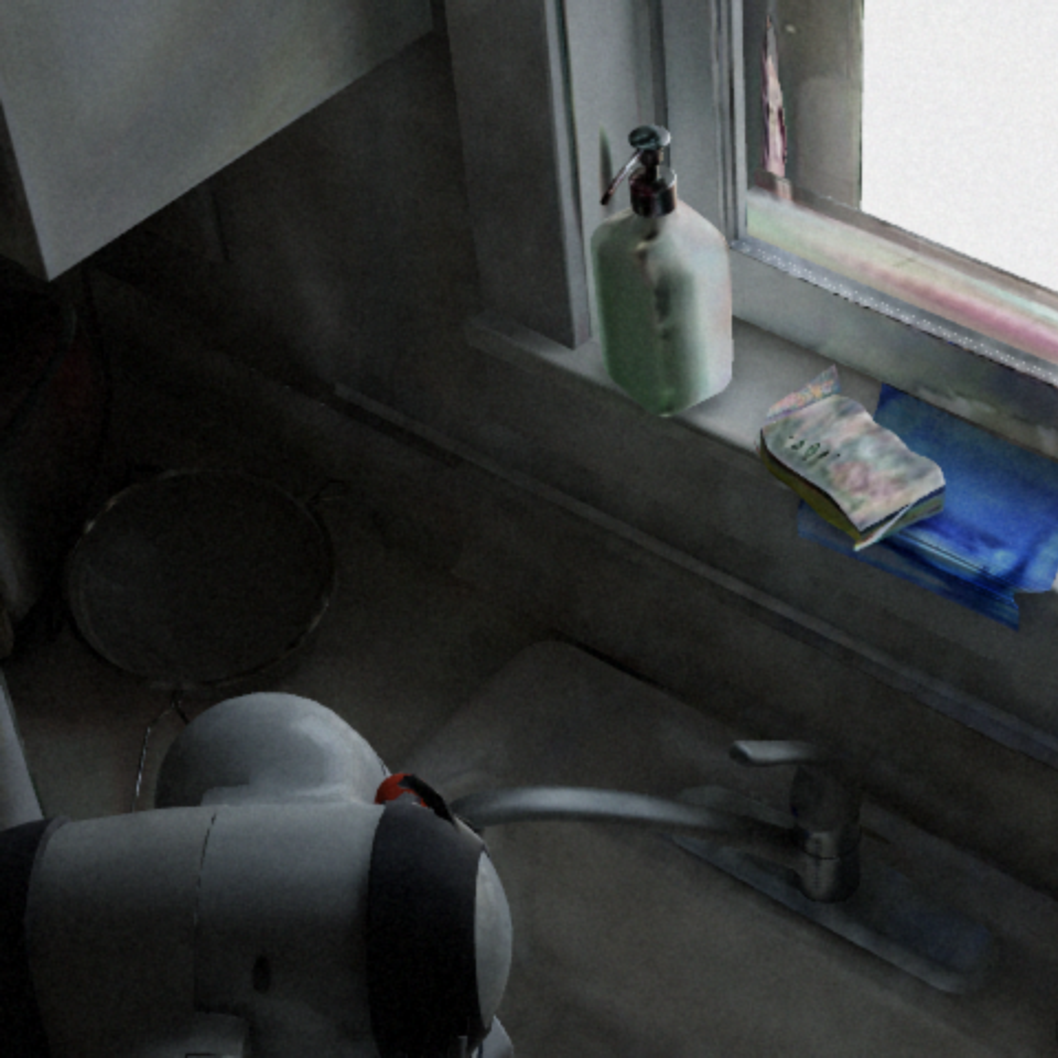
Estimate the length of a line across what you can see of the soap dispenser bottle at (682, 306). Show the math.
Real size ≈ 9.0 cm
Edges: (597, 315), (731, 301)
Size in pixels = √((731 - 597)² + (315 - 301)²) = 135 px
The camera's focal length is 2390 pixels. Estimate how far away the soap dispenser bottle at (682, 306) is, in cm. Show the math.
Distance from the camera = focal length × real size / size in pixels = 2390 × 9.0 / 135 = 159.3 cm
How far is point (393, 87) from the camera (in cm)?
161.6
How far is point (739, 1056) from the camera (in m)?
1.690
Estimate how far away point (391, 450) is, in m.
1.842
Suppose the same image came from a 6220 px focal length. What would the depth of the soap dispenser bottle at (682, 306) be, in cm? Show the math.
Distance from the camera = focal length × real size / size in pixels = 6220 × 9.0 / 135 = 414.7 cm
